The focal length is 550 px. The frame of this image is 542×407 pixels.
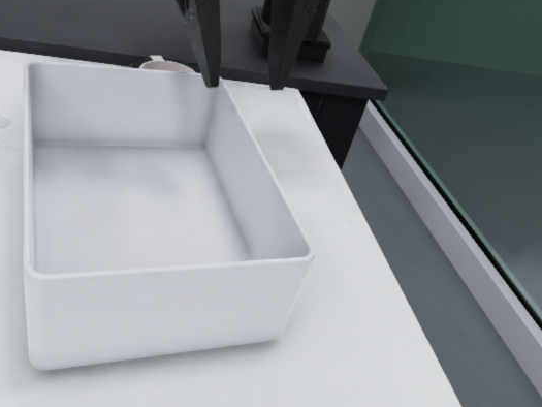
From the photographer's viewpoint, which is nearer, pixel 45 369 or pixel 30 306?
pixel 30 306

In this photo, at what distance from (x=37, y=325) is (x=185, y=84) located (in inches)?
6.80

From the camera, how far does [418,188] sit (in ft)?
5.641

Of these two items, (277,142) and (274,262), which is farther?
(277,142)

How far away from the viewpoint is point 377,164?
190.9 centimetres

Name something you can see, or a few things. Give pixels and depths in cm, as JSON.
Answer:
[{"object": "white bin", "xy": [186, 214], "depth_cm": 29.6}]

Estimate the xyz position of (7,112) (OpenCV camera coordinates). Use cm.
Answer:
(-16.1, -5.6, 33.5)

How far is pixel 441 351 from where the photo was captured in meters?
1.285

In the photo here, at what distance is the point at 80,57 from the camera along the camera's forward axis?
41.0 cm

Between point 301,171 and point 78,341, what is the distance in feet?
0.653

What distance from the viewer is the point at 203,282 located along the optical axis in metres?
0.202

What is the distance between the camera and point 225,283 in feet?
0.676

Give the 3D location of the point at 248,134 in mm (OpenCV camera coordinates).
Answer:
(-12, -35, 279)

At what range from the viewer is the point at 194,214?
297mm

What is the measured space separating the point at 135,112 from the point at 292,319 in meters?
0.153

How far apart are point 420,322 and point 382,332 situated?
114.7 centimetres

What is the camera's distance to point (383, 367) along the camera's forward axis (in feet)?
0.819

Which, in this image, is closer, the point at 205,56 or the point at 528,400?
the point at 205,56
